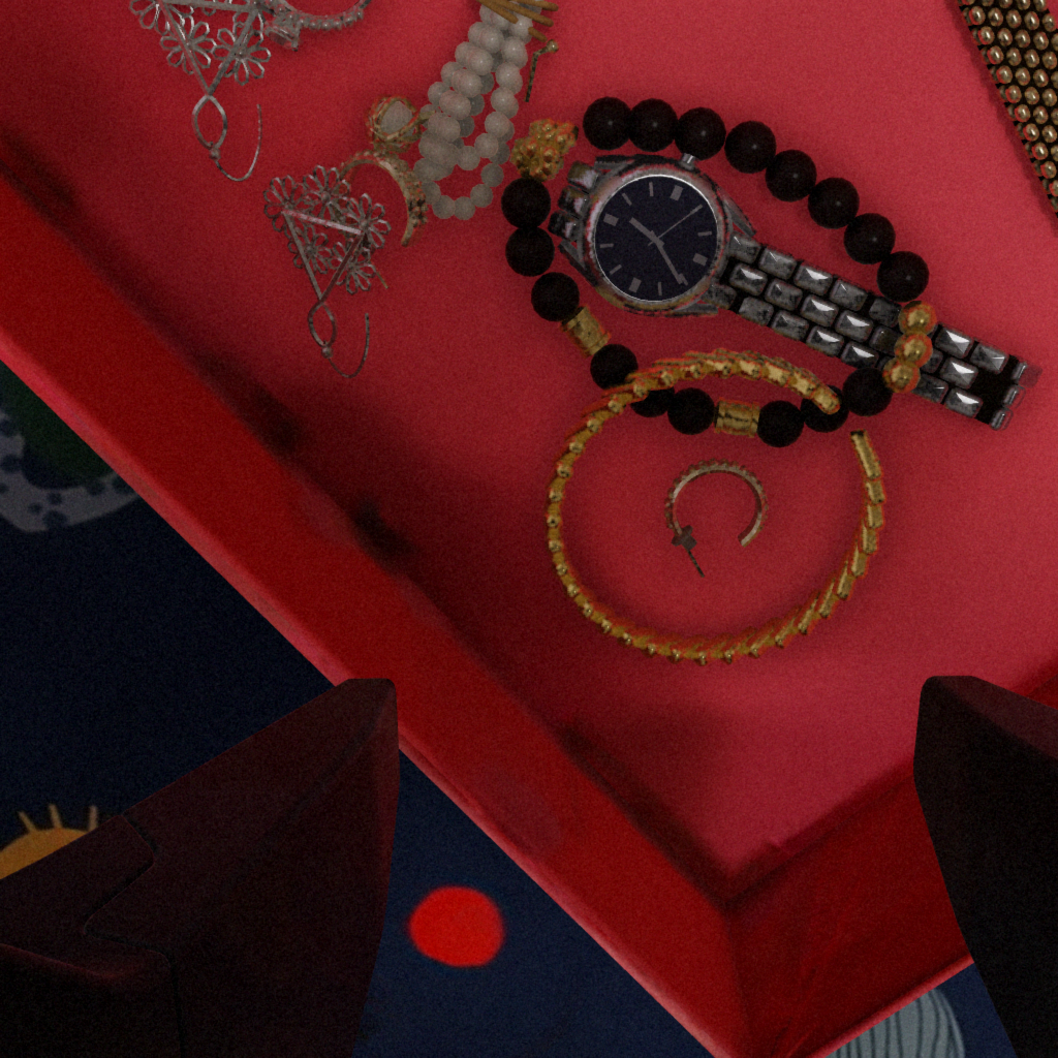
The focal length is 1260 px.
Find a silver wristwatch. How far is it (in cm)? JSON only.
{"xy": [651, 207], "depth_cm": 19.9}
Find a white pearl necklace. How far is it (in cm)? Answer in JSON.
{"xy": [437, 150], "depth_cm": 19.6}
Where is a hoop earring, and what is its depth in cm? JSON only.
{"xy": [742, 473], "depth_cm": 21.8}
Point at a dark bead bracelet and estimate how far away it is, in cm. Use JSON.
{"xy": [781, 170], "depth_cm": 19.7}
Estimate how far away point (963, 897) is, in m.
0.098
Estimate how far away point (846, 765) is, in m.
0.242
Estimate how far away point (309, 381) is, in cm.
21.9
